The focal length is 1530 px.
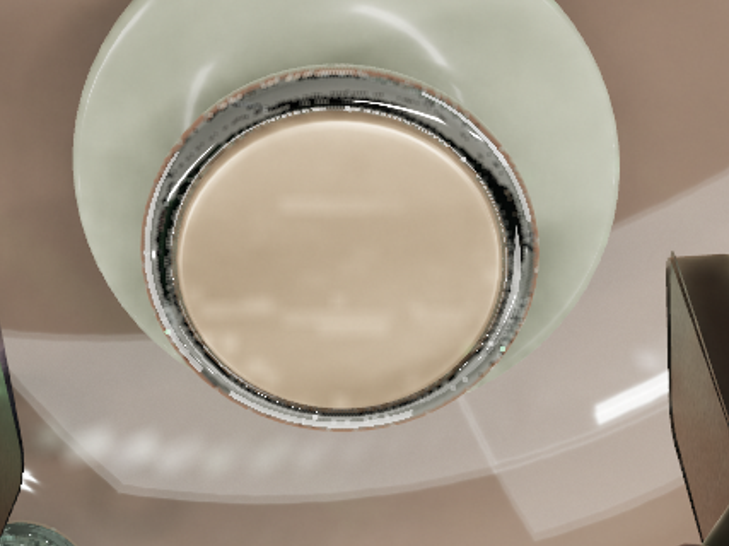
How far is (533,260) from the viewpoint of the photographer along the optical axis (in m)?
0.176

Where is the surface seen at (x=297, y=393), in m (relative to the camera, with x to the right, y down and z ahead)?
(-0.008, 0.014, 0.182)

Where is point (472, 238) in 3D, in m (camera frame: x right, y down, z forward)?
(0.012, -0.004, 0.173)

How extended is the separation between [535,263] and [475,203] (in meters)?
0.011

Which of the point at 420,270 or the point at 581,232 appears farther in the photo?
the point at 581,232

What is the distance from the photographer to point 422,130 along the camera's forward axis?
0.553 ft

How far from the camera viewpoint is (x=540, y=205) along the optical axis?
0.198 m

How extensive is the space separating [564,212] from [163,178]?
55mm

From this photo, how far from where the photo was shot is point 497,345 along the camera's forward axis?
0.591 ft

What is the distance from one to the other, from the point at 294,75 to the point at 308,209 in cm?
1.5

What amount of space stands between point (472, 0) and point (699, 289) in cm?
5.6

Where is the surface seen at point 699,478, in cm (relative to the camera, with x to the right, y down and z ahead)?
(3.3, 2.0, 14.8)

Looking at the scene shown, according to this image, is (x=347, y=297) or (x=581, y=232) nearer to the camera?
(x=347, y=297)

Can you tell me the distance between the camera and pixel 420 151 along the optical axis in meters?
0.169

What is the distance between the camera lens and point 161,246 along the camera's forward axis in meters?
0.175

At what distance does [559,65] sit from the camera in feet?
0.626

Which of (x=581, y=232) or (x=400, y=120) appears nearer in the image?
(x=400, y=120)

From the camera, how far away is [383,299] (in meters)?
0.176

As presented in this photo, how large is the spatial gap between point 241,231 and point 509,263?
0.101 ft

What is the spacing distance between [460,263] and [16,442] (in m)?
0.053

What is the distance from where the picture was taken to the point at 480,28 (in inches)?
7.42
